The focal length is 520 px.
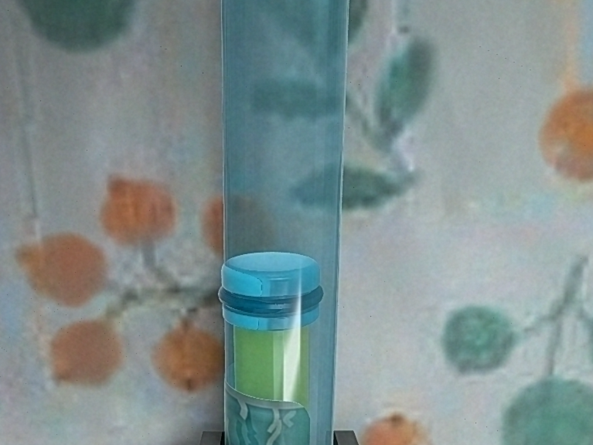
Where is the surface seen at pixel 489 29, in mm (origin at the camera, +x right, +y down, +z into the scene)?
(51, -51, 146)

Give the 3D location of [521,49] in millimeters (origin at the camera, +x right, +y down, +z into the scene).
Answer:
(60, -46, 147)

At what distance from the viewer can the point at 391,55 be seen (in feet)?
0.475

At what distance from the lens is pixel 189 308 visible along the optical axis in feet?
0.492

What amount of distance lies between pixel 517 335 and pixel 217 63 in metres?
0.118

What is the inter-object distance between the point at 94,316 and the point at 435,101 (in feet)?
0.378

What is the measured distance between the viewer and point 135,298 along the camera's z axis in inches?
5.84

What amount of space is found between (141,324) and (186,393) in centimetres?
2.6

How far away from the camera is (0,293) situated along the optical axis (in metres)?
0.145

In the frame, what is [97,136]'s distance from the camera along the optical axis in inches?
5.57

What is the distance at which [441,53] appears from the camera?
0.146m

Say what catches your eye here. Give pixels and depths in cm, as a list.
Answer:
- long plastic toy tube (268, 355): 10.6 cm

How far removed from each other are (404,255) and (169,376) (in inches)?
3.11

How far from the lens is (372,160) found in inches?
5.83

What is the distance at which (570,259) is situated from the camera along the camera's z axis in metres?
0.157
